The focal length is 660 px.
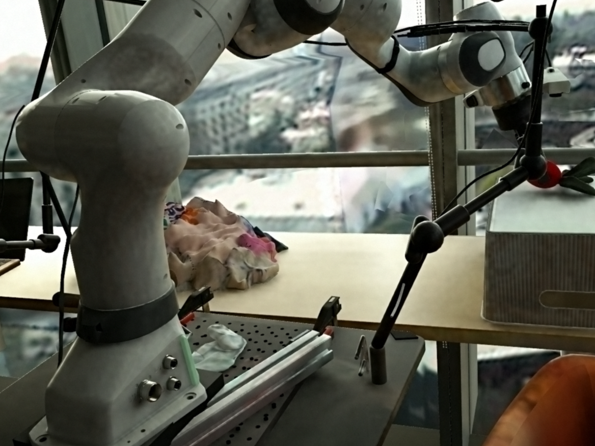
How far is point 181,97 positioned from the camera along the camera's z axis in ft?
2.662

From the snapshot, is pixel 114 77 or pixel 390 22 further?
pixel 390 22

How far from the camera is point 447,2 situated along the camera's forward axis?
4.619 feet

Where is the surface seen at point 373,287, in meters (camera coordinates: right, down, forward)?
(0.151, 0.128, 1.291)

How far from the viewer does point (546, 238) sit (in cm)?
104.0

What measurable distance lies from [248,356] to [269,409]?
0.153m

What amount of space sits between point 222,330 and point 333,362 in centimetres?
19.1

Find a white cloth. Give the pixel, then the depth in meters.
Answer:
(223, 353), 1.029 meters

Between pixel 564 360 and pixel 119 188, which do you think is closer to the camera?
pixel 119 188

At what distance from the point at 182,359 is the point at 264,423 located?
14.3cm

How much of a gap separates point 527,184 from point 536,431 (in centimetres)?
61.9

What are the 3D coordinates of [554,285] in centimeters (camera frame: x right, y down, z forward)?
(41.4, 10.1, 105.5)

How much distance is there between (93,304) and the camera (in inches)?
30.49

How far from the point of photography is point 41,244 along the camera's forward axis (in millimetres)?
1294

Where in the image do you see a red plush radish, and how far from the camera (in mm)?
(567,178), 1182 mm

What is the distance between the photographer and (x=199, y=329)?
1.135 m

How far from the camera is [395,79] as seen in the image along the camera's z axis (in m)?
1.178

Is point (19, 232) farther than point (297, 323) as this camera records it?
Yes

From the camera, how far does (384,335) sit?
0.909 meters
